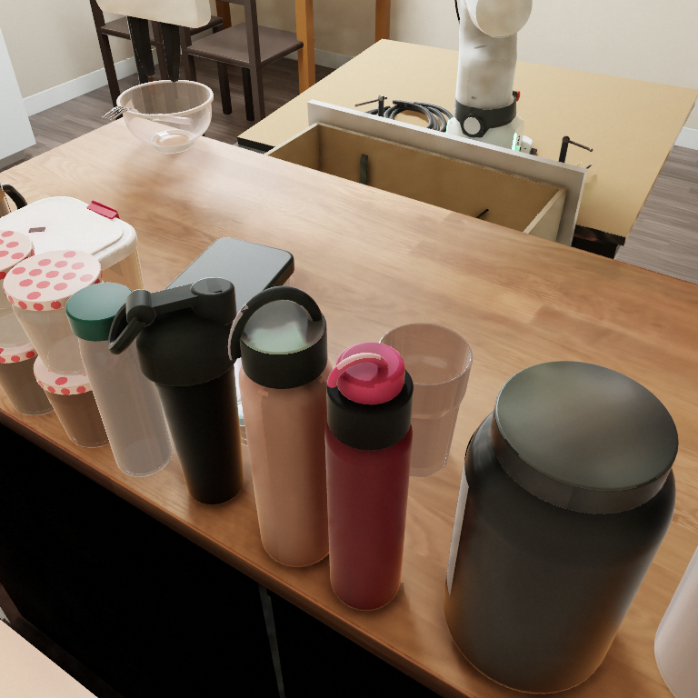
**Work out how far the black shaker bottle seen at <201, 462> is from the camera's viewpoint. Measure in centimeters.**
The distance from the camera to the black shaker bottle seen at <201, 462> comes out to 60.3 centimetres.

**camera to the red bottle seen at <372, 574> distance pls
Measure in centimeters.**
The red bottle seen at <372, 574> lies at roughly 53.1 centimetres from the camera.

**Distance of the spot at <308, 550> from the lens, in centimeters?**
The camera sees the spot at <308, 550> at a depth of 58.1 centimetres.

